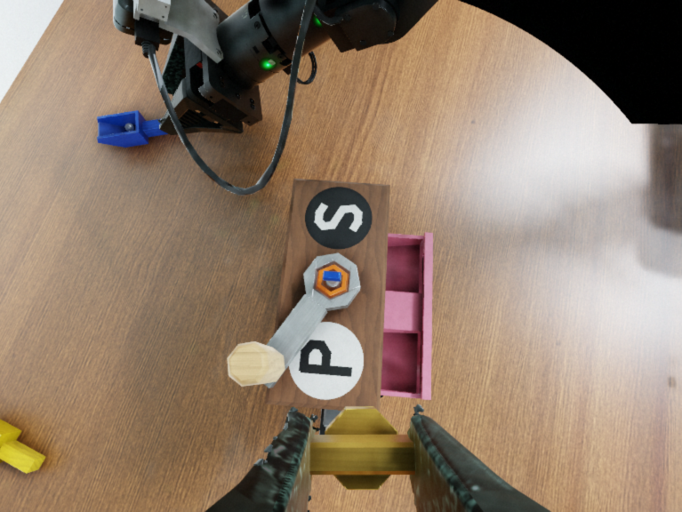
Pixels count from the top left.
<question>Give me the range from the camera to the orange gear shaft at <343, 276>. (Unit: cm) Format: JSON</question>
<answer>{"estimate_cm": 19.9}</answer>
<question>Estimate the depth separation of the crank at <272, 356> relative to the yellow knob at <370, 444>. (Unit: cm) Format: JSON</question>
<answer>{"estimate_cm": 6.6}</answer>
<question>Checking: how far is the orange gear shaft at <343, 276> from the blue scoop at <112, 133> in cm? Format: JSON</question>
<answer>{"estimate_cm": 36.7}</answer>
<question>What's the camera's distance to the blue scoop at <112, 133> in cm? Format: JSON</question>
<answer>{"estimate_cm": 42.3}</answer>
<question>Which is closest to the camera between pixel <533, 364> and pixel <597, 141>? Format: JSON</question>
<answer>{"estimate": "pixel <533, 364>"}</answer>
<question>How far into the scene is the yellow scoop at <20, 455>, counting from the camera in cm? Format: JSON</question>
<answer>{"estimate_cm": 32.7}</answer>
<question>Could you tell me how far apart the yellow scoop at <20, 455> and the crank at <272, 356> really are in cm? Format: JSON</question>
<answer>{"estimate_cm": 32.2}</answer>
